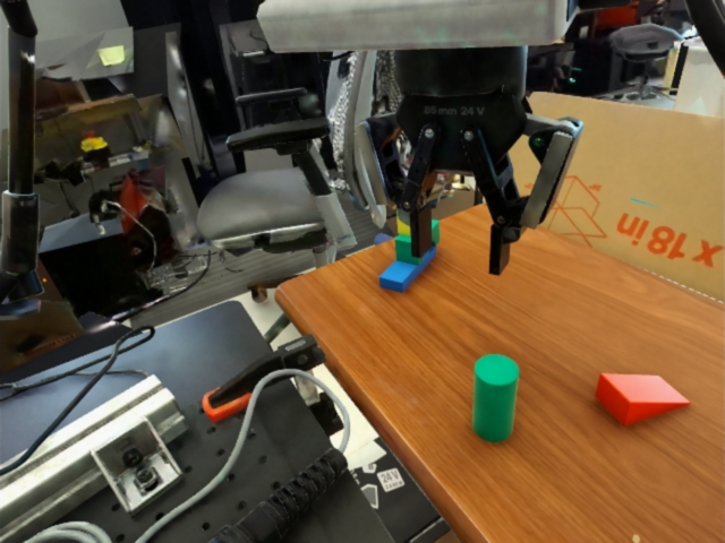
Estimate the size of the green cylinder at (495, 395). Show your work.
Real size ≈ 6.7 cm
Edge pixels: (493, 442), (497, 354)
Size in the image = √((497 − 493)² + (442 − 354)²) = 88 px
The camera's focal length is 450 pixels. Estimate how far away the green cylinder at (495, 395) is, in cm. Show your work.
Depth = focal length × real size / size in the image = 450 × 6.7 / 88 = 34.3 cm
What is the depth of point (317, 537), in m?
0.287
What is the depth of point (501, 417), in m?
0.318
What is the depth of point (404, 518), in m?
1.021
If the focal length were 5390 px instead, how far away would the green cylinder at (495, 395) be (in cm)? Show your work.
Depth = focal length × real size / size in the image = 5390 × 6.7 / 88 = 410.4 cm
